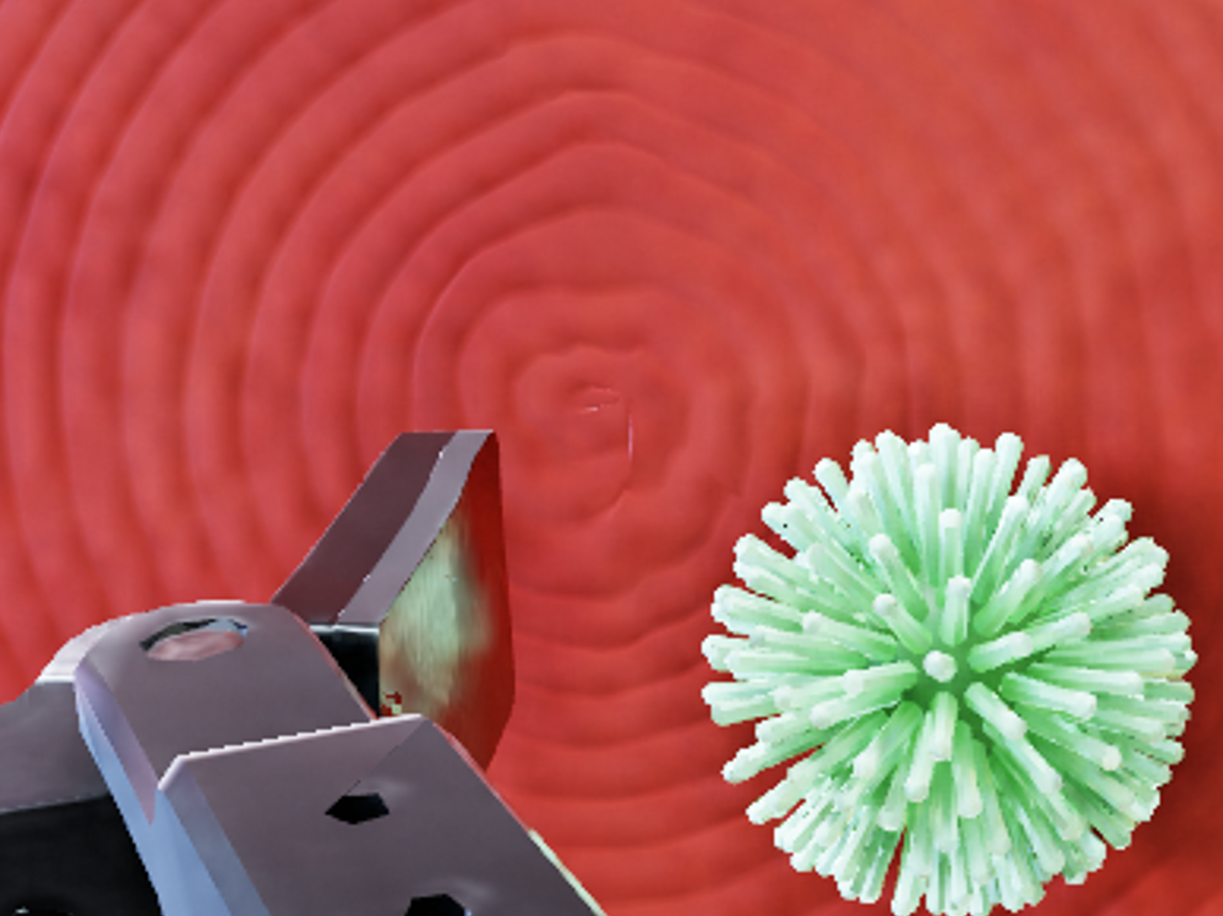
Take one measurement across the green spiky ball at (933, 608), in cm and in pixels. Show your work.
True span ≈ 3.7 cm
Opposite edges: (890, 433), (1009, 908)
Apparent span = √((1009 - 890)² + (908 - 433)²) = 490 px
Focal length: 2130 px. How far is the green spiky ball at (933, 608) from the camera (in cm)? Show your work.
Distance = focal length · true span / apparent span = 2130 · 3.7 / 490 = 16.1 cm
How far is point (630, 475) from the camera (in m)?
0.179
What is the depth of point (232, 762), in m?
0.084
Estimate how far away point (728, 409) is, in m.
0.179
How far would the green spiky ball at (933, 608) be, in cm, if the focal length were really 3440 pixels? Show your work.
Distance = focal length · true span / apparent span = 3440 · 3.7 / 490 = 26.0 cm
